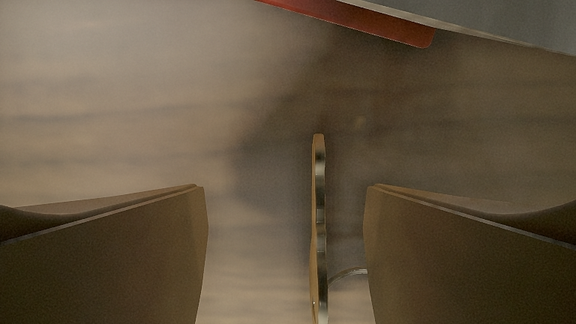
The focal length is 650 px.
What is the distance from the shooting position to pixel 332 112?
12.7cm

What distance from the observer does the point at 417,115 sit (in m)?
0.13

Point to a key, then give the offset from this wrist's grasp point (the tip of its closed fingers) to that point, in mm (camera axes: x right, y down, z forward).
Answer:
(318, 280), offset (6, 14, 3)

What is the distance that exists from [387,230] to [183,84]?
52mm

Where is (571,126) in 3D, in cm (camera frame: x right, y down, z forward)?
(5.6, -0.7, 12.8)

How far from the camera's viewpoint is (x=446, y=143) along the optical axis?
13.0 centimetres

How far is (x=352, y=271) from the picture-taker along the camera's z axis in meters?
0.13

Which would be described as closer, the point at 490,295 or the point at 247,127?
the point at 490,295

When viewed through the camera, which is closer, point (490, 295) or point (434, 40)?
point (490, 295)

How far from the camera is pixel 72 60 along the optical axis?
0.404ft

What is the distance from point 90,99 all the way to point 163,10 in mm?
23

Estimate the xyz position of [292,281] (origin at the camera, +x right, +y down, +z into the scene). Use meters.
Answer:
(0.001, 0.026, 0.142)

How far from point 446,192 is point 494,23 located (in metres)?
0.06

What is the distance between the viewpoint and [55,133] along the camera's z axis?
0.423 feet

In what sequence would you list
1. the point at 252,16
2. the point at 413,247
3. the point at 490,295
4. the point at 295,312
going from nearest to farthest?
the point at 490,295 < the point at 413,247 < the point at 252,16 < the point at 295,312

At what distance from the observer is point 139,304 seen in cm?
7.3

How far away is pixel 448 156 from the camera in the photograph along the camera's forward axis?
0.13 metres
